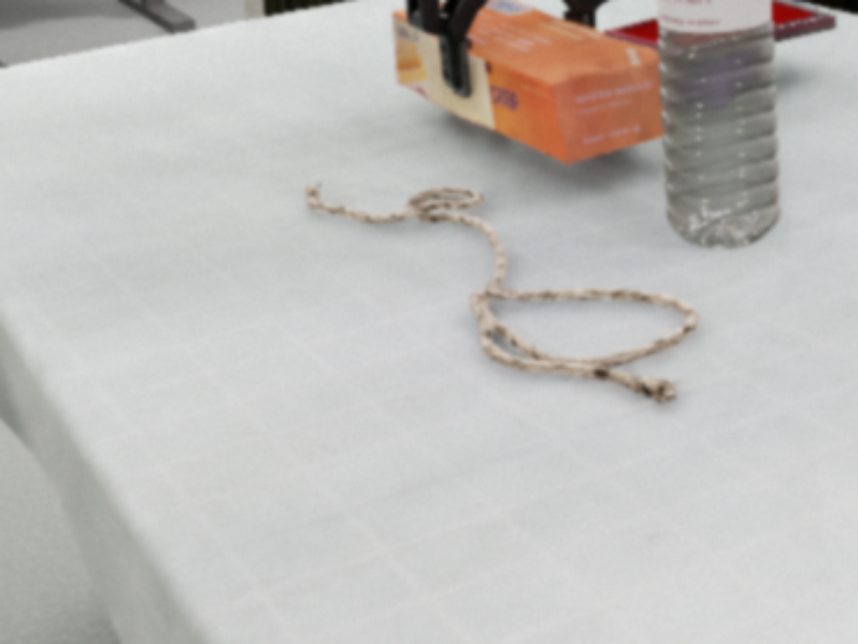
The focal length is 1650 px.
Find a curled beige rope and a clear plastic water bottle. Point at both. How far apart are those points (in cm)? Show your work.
Curled beige rope: pixel (477, 303), depth ≈ 78.3 cm
Clear plastic water bottle: pixel (717, 203), depth ≈ 83.6 cm
Difference across the image ≈ 12.9 cm
Depth difference = 83.6 - 78.3 = 5.3 cm
Straight-line distance = sqrt(difference across the image^2 + depth difference^2) = sqrt(12.9^2 + 5.3^2) = 13.9 cm
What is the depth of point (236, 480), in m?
0.661
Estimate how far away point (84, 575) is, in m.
2.013
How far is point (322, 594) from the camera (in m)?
0.577
